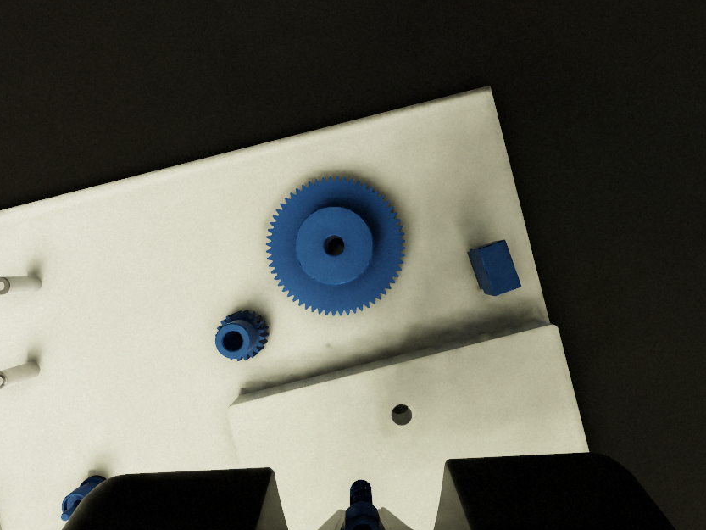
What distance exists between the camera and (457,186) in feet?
0.647

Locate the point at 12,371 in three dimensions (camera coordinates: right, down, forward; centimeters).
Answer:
(-14.8, 4.7, 18.7)

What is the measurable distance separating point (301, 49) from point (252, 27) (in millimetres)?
26

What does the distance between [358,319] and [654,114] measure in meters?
0.174

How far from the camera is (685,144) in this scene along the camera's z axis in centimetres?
20.1

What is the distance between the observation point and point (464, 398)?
18.4cm

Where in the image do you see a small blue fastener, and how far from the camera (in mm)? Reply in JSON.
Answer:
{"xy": [361, 506], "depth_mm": 135}

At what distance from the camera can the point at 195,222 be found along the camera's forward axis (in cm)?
20.0

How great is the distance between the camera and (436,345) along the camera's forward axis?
0.198 metres

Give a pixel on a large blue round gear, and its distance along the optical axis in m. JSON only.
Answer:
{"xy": [364, 276], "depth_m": 0.188}

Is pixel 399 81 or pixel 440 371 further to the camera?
pixel 399 81

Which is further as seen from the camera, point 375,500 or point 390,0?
point 390,0

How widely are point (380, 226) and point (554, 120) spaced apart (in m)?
0.101

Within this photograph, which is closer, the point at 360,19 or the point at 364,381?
the point at 364,381

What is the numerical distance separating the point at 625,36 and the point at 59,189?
0.931 ft

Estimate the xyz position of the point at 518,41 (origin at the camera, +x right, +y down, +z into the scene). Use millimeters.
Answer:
(80, -107, 203)

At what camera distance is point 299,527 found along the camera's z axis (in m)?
0.185

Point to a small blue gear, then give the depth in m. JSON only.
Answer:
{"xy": [249, 330], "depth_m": 0.182}

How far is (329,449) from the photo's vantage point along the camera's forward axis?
18.5 centimetres

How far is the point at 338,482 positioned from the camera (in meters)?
0.185
